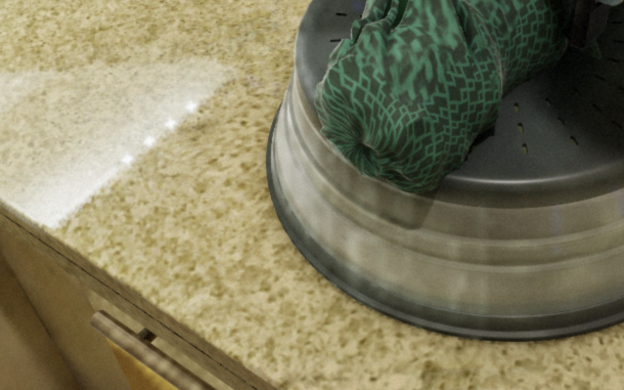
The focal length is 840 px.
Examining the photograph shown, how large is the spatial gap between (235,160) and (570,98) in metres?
0.200

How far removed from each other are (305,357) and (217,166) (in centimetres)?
14.1

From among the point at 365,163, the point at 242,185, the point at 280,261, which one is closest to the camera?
the point at 365,163

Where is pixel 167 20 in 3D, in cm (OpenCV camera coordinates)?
(-10.2, -12.3, 59.5)

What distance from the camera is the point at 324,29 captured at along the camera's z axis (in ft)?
1.444

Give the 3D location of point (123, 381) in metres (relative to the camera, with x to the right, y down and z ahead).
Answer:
(-0.165, 0.163, 0.744)

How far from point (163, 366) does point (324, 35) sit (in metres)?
0.206

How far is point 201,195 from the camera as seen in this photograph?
1.580 ft

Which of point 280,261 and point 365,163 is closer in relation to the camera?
point 365,163

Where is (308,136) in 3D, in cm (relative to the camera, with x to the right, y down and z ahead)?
(-0.2, -2.9, 42.3)

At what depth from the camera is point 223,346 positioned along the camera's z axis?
0.414 metres

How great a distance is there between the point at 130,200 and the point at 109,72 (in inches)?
4.69

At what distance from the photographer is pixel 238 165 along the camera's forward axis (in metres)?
0.494

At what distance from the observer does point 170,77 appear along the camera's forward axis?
0.553 metres

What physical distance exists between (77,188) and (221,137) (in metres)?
0.089

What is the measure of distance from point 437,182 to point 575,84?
9.0cm

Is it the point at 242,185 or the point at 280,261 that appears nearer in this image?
the point at 280,261

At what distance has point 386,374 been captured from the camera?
1.298ft

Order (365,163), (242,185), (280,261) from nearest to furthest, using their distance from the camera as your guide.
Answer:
(365,163)
(280,261)
(242,185)

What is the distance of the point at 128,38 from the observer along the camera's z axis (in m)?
0.585

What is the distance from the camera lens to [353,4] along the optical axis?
452 millimetres

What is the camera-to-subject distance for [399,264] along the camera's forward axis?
0.399 m
